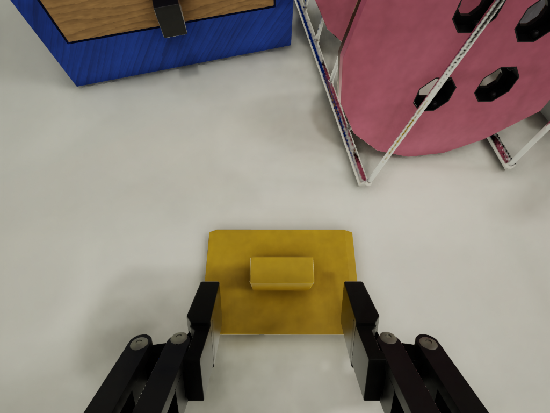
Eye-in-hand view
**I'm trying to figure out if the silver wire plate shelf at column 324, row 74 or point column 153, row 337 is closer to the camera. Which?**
point column 153, row 337

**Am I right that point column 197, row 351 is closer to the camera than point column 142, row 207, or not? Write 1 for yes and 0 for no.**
1

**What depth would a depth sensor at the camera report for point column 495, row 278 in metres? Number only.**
0.149

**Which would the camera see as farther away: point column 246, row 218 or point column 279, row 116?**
point column 279, row 116

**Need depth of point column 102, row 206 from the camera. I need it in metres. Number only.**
0.164

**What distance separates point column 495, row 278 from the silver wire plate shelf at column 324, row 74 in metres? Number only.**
0.145

